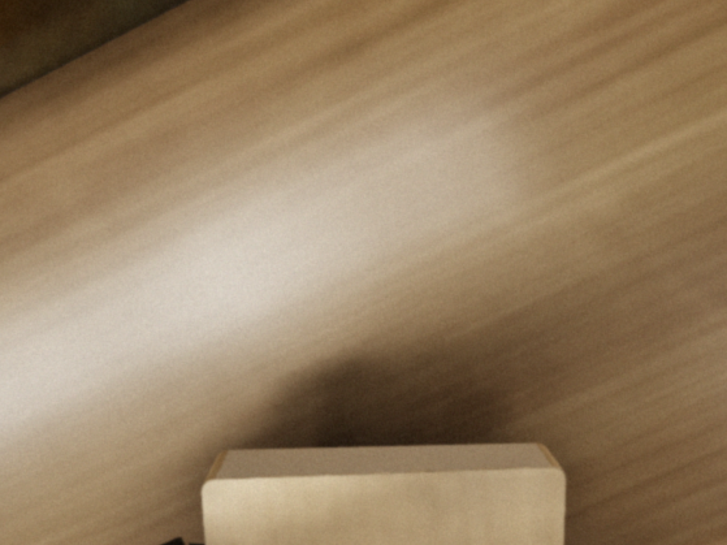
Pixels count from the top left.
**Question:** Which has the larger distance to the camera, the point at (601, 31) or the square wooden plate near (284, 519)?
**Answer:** The point at (601, 31)

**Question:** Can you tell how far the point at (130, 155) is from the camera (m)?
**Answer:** 0.099 meters

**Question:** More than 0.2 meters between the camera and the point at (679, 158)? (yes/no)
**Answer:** No

